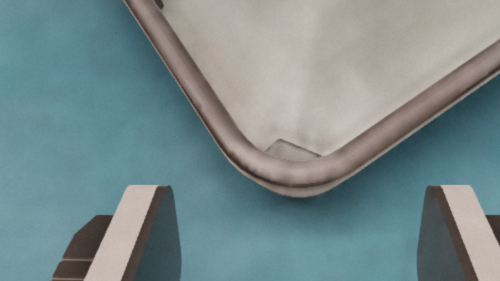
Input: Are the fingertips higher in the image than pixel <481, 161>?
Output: No.
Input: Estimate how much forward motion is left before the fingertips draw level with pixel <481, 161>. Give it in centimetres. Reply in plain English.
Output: Pixel <481, 161> lies ahead of the gripper tips, along the gripper axis, by 6.5 cm.
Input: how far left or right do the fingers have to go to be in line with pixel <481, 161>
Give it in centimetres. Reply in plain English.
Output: Lining my fingers up with pixel <481, 161> takes a sideways move of 5.3 cm to the right.
